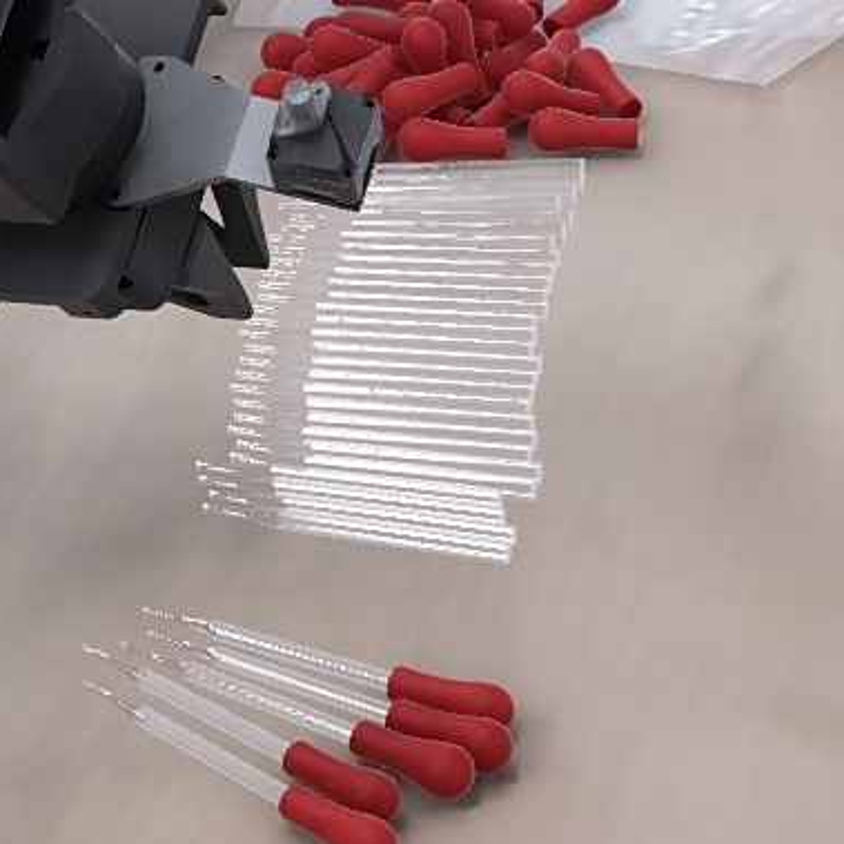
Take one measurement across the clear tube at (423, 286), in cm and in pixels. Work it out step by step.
True span ≈ 9.6 cm
Opposite edges: (256, 283), (547, 289)
Span in pixels = √((547 − 256)² + (289 − 283)²) = 291 px
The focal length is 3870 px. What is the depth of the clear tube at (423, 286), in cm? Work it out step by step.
Depth = focal length × true span / span in pixels = 3870 × 9.6 / 291 = 127.7 cm
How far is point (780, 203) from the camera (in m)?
1.32
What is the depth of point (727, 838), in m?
1.05
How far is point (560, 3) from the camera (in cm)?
143.3
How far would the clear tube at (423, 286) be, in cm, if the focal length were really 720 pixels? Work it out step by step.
Depth = focal length × true span / span in pixels = 720 × 9.6 / 291 = 23.8 cm
